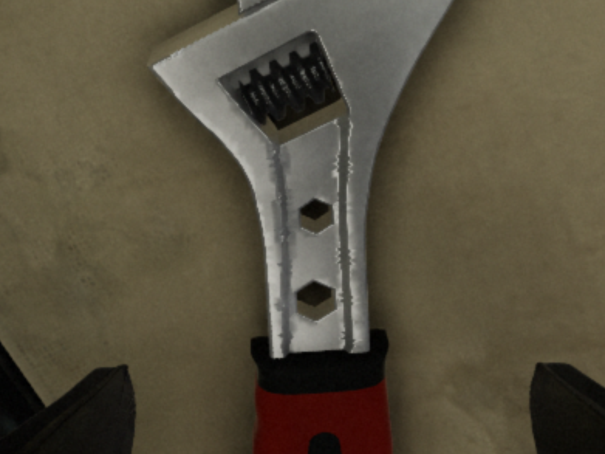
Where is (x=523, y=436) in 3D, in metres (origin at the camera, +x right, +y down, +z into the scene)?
(0.057, 0.054, 0.217)

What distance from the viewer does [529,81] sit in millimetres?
184

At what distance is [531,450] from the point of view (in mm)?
219

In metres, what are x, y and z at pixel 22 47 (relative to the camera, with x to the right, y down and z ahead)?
(-0.062, -0.039, 0.182)

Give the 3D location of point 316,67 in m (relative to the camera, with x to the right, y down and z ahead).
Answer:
(0.003, -0.032, 0.170)

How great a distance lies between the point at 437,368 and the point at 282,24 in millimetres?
96

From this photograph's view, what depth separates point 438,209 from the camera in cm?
19.5

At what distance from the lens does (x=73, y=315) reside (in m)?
0.21

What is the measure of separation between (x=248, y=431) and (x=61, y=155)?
0.09 meters

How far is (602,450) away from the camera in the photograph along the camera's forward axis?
114 mm

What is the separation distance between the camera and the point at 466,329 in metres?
0.21

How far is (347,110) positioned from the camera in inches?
6.73

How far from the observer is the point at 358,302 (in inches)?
7.42

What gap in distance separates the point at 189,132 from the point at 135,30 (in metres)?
0.03

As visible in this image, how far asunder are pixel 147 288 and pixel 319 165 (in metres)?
0.06

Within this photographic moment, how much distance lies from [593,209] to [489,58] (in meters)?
0.04

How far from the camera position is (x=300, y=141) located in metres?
0.17
